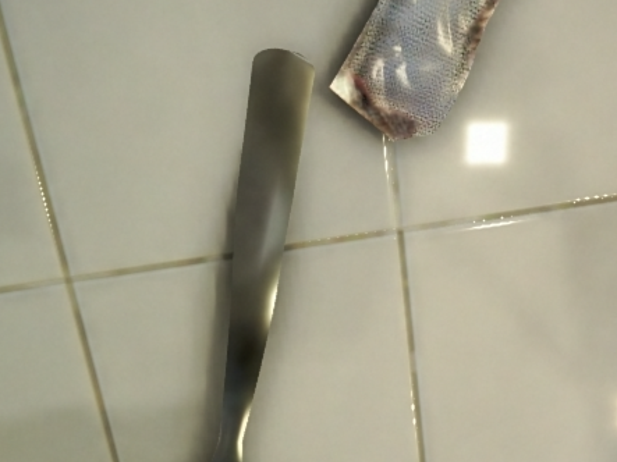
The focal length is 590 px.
how far between the surface at (465, 309) and the surface at (41, 274)
Give it in centimeters. Answer: 14.6 cm.
Is the surface at (587, 301) out past 9 cm from the camera? (Y/N) Answer: Y.
distance camera the surface at (0, 43)
Give it in centimeters. Answer: 18.9 cm.
What's the camera depth reading for the surface at (465, 309) (centimeters)? Answer: 21.3 cm.
Find the depth of the surface at (610, 427). Give it in centimeters. Answer: 22.5 cm.
Quick check: how far is the surface at (0, 43) from the surface at (613, 60) (centimeters)? Answer: 19.5 cm.
